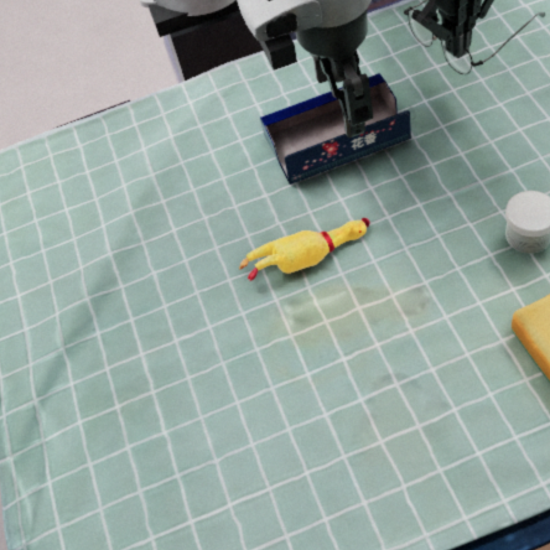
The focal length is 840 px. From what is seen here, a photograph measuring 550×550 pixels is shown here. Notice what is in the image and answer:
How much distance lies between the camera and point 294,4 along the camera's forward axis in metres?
0.767

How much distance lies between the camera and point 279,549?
784mm

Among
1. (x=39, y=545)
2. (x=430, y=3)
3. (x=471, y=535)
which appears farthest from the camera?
(x=430, y=3)

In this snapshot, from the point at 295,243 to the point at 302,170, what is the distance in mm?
113

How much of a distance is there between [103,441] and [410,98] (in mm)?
557

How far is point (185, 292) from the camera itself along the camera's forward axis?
3.112ft

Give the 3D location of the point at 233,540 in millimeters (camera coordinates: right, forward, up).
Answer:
(-38, 795, -244)

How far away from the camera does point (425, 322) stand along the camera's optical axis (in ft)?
2.901

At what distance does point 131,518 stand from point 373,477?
0.233m

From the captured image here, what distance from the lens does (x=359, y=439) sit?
0.829 m

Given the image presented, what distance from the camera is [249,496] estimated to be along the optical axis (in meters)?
0.815

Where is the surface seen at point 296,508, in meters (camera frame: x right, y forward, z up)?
(0.020, 0.802, -0.217)

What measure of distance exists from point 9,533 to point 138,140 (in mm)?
500

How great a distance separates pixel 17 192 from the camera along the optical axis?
1065 mm

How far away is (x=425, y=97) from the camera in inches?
41.35

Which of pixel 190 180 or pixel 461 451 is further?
pixel 190 180
